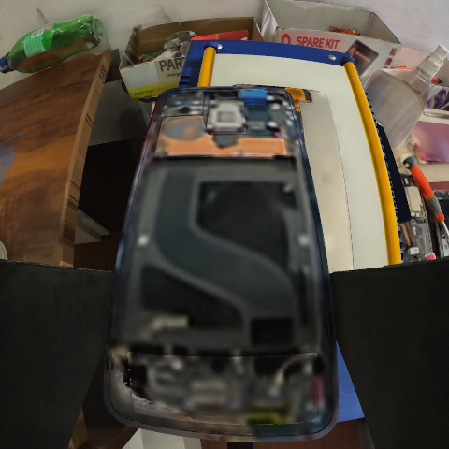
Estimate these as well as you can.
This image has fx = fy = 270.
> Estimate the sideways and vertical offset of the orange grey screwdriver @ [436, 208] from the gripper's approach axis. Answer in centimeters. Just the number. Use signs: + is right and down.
+22.6, +4.3
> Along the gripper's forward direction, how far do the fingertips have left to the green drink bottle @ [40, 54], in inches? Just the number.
9.3
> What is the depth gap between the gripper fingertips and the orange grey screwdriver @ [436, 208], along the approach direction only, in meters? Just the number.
0.140
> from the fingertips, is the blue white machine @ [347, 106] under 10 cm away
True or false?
False.
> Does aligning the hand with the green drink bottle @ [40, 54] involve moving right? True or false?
False.
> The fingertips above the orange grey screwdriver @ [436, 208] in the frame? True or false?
False.
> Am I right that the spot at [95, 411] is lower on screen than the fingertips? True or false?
True.
